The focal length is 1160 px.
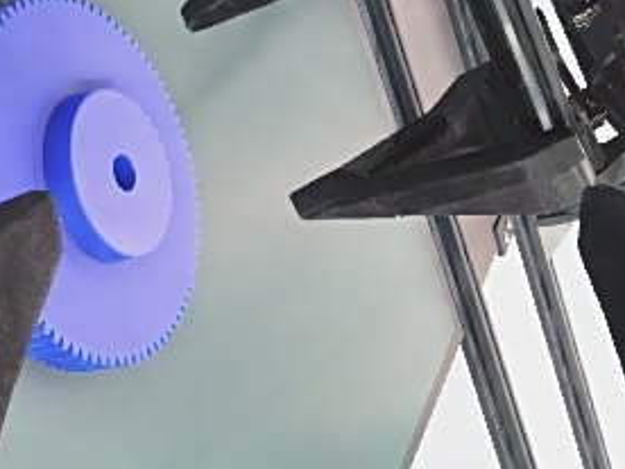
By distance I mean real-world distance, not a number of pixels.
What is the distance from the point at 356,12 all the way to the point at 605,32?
1.096 ft

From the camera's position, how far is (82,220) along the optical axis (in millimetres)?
356

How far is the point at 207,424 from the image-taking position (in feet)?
1.453

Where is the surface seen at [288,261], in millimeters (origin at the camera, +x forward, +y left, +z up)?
(530, 11, -12)

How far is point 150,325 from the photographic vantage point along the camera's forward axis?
15.46 inches

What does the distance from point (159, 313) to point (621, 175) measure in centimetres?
16.2

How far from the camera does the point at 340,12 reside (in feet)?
2.099

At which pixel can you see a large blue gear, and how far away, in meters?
[44,98], 0.362 meters

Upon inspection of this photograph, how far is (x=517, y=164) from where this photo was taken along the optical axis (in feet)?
1.167

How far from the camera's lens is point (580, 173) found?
364mm

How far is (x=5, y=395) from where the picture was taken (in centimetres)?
15.0

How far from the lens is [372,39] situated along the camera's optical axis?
2.223 ft

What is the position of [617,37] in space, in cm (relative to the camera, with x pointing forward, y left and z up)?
(33.1, -8.8, 5.7)
